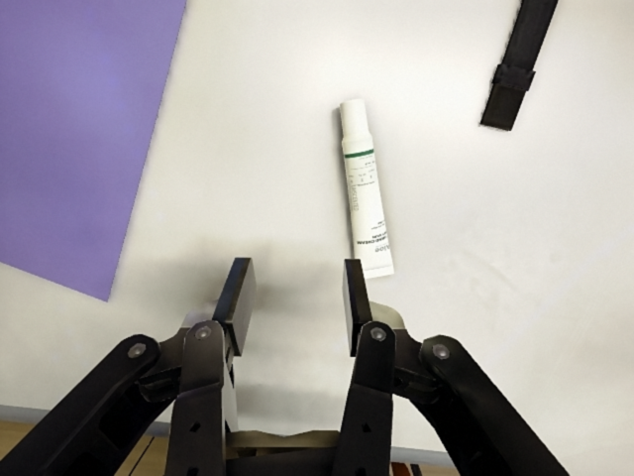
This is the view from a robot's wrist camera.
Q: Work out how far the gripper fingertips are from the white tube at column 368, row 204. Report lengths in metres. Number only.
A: 0.10
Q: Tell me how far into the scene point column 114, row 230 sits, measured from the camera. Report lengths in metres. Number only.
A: 0.24
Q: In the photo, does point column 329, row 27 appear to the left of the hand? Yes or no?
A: No
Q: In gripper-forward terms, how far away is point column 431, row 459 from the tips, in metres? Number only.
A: 0.02
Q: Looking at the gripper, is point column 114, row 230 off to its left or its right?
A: left
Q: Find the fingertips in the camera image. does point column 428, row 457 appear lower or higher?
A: Lower
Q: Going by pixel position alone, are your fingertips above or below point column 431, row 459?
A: Above
